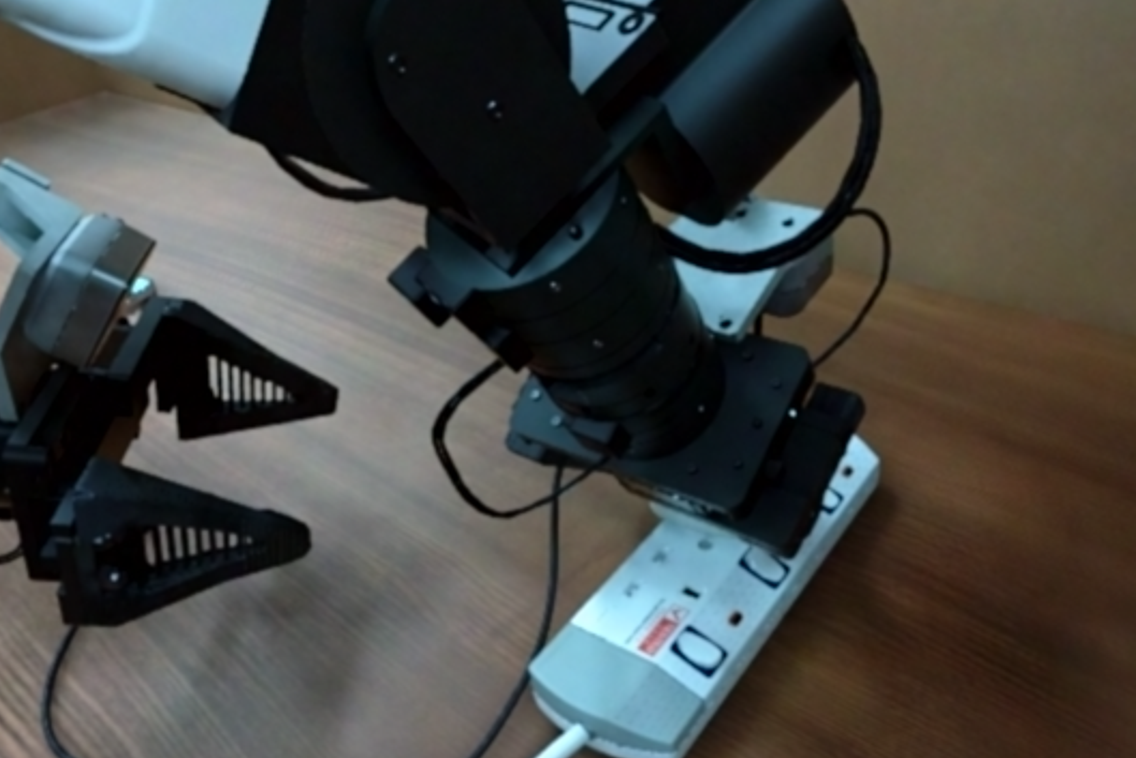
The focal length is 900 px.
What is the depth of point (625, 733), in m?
0.34
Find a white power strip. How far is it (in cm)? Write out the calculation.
Pixel: (662, 617)
Edges: (648, 539), (773, 629)
Apparent size = √((773 - 648)² + (629 - 539)²) = 154 px
Actual size ≈ 6.8 cm
Depth = focal length · actual size / apparent size = 900 · 6.8 / 154 = 39.7 cm
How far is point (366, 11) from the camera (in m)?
0.17
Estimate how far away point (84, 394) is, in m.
0.35
